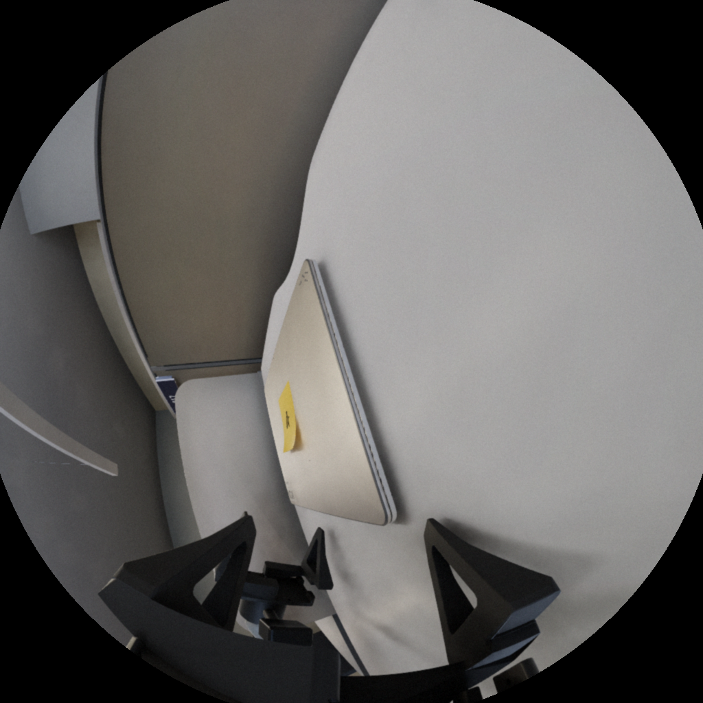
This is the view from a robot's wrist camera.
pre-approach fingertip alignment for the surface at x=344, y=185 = right 0.1 centimetres; up 21.1 centimetres
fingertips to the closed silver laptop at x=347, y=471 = 5.9 centimetres
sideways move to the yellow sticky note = left 6.4 centimetres
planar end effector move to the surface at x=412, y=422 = right 3.9 centimetres; up 5.0 centimetres
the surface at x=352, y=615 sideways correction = right 0.8 centimetres
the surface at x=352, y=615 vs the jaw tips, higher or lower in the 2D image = lower
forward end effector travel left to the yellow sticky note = 17.8 centimetres
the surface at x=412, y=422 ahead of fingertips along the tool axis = 2.8 centimetres
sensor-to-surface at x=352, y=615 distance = 23.6 centimetres
